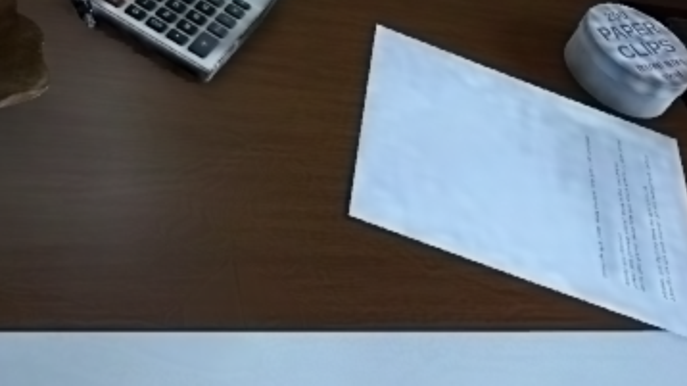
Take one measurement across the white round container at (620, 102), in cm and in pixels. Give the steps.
Actual size: about 9.7 cm
Edge pixels: (564, 50), (660, 113)
Apparent size = sqrt((660 - 564)^2 + (113 - 50)^2) = 115 px
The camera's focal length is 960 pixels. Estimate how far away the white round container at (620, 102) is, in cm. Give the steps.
Depth = focal length * actual size / apparent size = 960 * 9.7 / 115 = 81.0 cm
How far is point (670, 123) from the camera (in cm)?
83.7
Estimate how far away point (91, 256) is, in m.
0.541
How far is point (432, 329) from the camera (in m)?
0.590
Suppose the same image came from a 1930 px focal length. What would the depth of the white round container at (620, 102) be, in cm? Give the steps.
Depth = focal length * actual size / apparent size = 1930 * 9.7 / 115 = 162.8 cm
